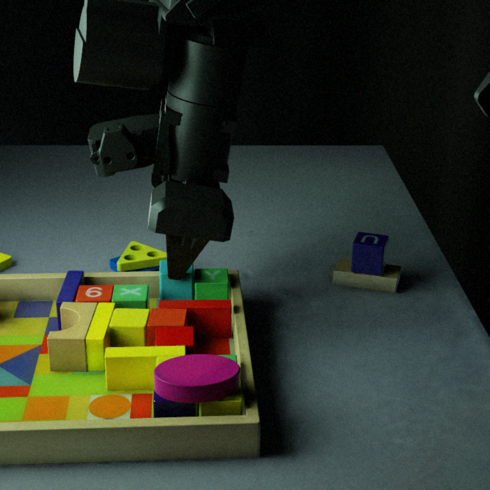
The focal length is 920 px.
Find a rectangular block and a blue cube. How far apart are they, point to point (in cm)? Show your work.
Rectangular block: at (390, 273), depth ≈ 84.8 cm
Blue cube: at (375, 261), depth ≈ 83.8 cm
Gap in the image plane ≈ 1.9 cm
Depth gap = 84.8 - 83.8 = 1.0 cm
Total distance = √(gap in the image plane² + depth gap²) = √(1.9² + 1.0²) = 2.1 cm
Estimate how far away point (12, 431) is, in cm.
59.6
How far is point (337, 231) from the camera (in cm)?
97.5
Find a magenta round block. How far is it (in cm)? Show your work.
Position in the image: (175, 377)
Edge pixels: (153, 378), (239, 378)
Apparent size = 239 - 153 = 86 px
Real size ≈ 5.8 cm
Depth = focal length · real size / apparent size = 920 · 5.8 / 86 = 62.0 cm
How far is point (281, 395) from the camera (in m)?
0.687
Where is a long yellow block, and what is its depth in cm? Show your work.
Position in the image: (126, 372)
Edge pixels: (144, 346), (145, 389)
Apparent size = √((145 - 144)² + (389 - 346)²) = 43 px
Real size ≈ 3.2 cm
Depth = focal length · real size / apparent size = 920 · 3.2 / 43 = 68.5 cm
